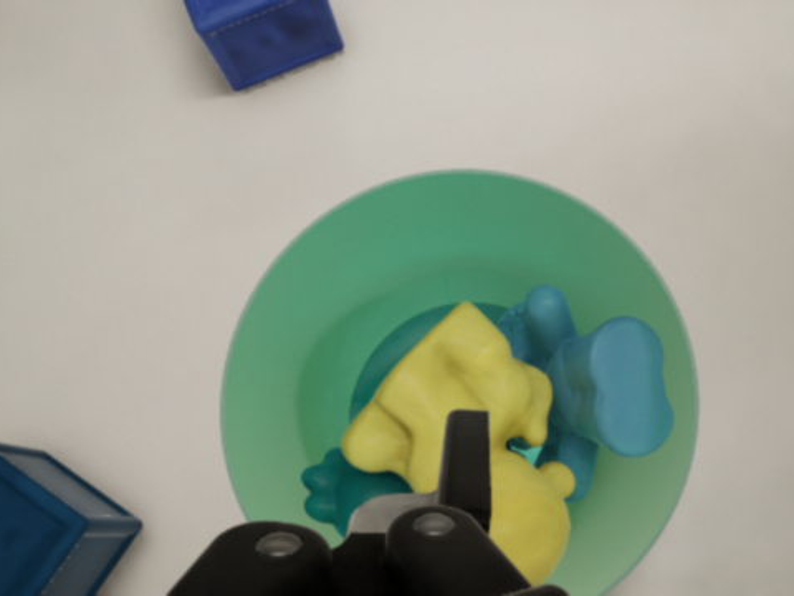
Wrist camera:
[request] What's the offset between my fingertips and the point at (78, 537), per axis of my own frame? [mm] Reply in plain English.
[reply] The move is 166 millimetres to the left, 96 millimetres down and 137 millimetres forward.
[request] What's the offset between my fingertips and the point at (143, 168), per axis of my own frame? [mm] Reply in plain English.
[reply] The move is 176 millimetres to the left, 11 millimetres up and 263 millimetres forward.
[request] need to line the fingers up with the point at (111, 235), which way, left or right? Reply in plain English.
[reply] For the point at (111, 235), it's left.
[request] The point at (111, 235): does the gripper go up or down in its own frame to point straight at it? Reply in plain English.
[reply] In the gripper's frame, the vertical direction toward the point at (111, 235) is down.
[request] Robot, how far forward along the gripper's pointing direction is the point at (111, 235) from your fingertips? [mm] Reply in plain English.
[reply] Estimated 248 millimetres.
